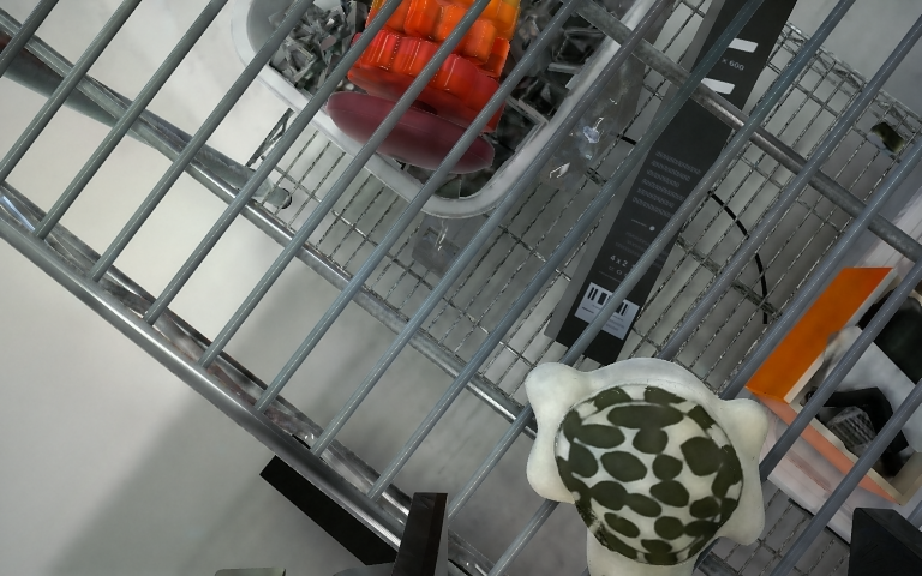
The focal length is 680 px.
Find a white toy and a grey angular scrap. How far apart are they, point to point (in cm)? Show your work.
White toy: pixel (681, 484), depth ~ 15.9 cm
Grey angular scrap: pixel (333, 39), depth ~ 63.7 cm
Difference in the image plane ~ 32.8 cm
Depth difference = 63.7 - 15.9 = 47.8 cm
Total distance = sqrt(difference in the image plane**2 + depth difference**2) = sqrt(32.8**2 + 47.8**2) = 58.0 cm
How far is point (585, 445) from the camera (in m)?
0.165
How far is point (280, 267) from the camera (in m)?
0.190
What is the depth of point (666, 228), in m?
0.187
